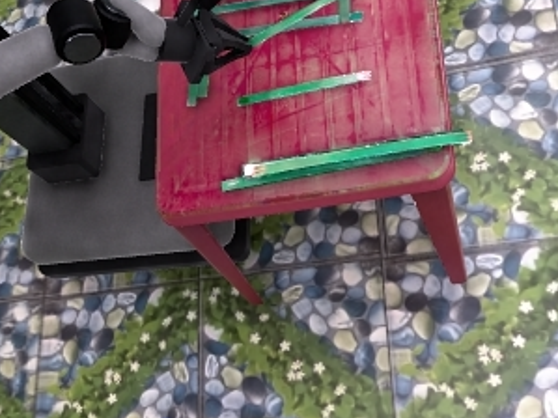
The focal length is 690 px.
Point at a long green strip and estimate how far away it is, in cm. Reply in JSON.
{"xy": [413, 146], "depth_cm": 90.1}
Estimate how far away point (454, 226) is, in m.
1.069
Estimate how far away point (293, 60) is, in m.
1.019
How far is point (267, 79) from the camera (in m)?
1.025
